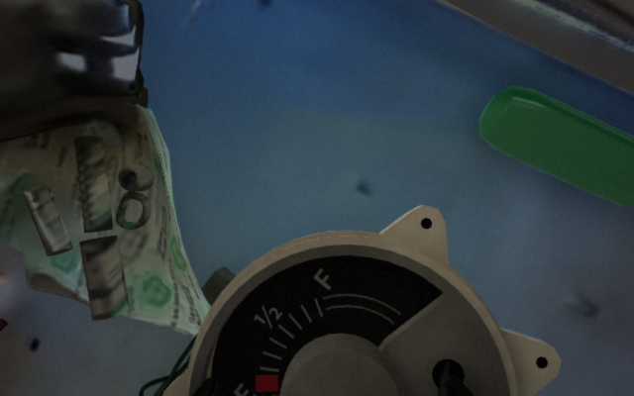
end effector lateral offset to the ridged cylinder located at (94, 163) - Left by 9.5cm.
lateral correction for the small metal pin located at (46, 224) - Left.
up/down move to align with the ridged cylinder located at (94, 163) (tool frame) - Up by 4.0cm.
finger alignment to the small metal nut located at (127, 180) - Left by 8.2cm, up by 3.4cm.
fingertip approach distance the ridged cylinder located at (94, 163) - 6.5cm.
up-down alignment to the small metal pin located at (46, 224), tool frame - Up by 1.8cm.
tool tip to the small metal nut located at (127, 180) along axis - 6.3cm.
